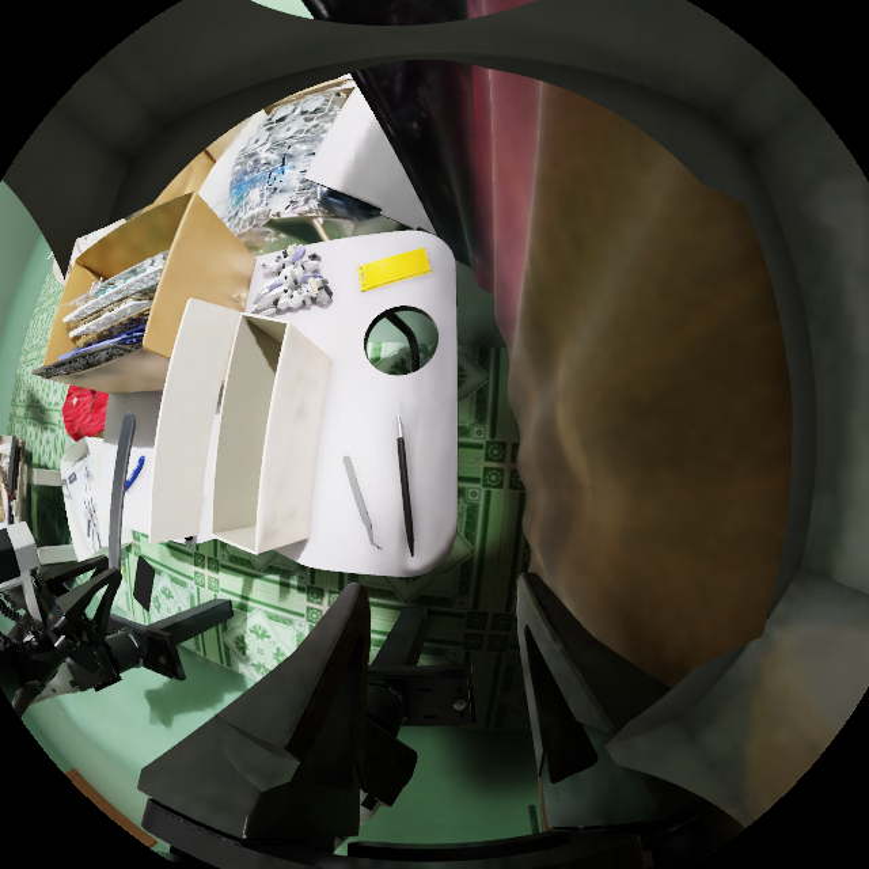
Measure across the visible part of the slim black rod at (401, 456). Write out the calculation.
Physical size ≈ 15.8 cm
Edges: (397, 402), (411, 556)
Apparent size = √((411 - 397)² + (556 - 402)²) = 155 px
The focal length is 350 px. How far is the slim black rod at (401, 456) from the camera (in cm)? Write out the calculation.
Depth = focal length · physical size / apparent size = 350 · 15.8 / 155 = 35.7 cm
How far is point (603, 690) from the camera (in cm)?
4.4
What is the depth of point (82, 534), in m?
0.615
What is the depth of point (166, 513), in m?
0.214
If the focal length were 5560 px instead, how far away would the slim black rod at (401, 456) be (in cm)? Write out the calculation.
Depth = focal length · physical size / apparent size = 5560 · 15.8 / 155 = 566.8 cm
